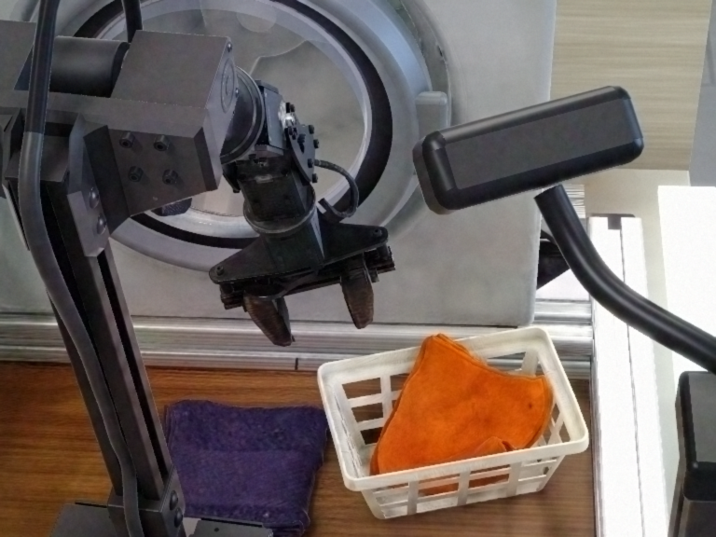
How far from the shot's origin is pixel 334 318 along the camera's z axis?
3.575 feet

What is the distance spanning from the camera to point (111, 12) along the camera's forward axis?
3.045 feet

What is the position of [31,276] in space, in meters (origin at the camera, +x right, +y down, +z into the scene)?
(-0.216, 0.005, 1.083)

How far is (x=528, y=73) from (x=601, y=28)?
0.442 metres

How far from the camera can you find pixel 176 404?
107.1 centimetres

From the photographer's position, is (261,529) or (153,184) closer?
(153,184)

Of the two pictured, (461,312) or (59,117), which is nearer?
(59,117)

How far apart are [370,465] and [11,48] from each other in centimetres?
51.4

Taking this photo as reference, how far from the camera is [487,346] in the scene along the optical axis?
104.6cm

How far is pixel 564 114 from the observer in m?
0.562

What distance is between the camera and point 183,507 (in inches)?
28.36

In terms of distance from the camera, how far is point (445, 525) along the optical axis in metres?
1.013

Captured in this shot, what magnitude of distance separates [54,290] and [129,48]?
90 millimetres

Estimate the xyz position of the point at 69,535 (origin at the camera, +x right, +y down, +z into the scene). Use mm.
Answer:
(-129, 120, 734)

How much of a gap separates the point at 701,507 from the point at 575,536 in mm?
459

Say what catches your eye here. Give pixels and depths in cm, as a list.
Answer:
- white plastic basket [351,368]: 103.4 cm

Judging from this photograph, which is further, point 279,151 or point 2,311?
point 2,311

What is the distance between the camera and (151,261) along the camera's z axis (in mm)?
1066
